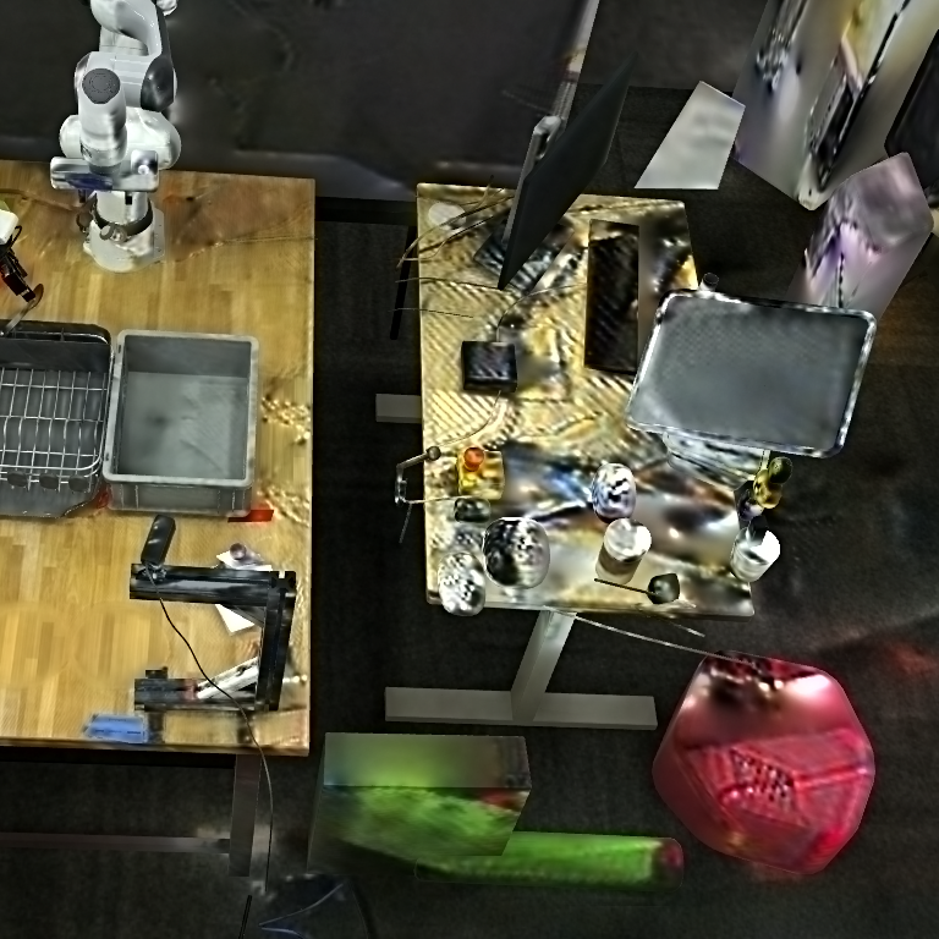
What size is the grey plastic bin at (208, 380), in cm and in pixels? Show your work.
Actual size ~ 30.0 cm
Edges: (107, 419), (255, 427)
Apparent size = sqrt((255 - 107)**2 + (427 - 419)**2) = 148 px
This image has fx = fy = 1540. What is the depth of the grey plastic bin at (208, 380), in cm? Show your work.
Depth = focal length * actual size / apparent size = 1540 * 30.0 / 148 = 312.2 cm
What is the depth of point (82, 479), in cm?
301.4
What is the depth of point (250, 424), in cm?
314.2
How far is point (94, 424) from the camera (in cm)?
322.5
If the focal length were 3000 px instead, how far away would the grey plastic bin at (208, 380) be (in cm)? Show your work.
Depth = focal length * actual size / apparent size = 3000 * 30.0 / 148 = 608.1 cm
